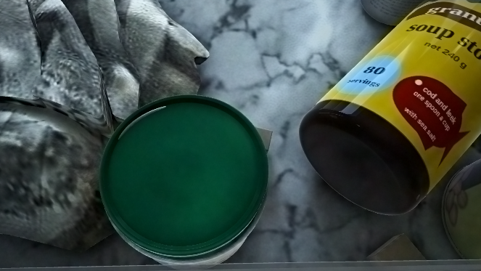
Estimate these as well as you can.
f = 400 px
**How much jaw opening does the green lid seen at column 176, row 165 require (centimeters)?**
8.5

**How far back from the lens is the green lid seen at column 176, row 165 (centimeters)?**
20.3

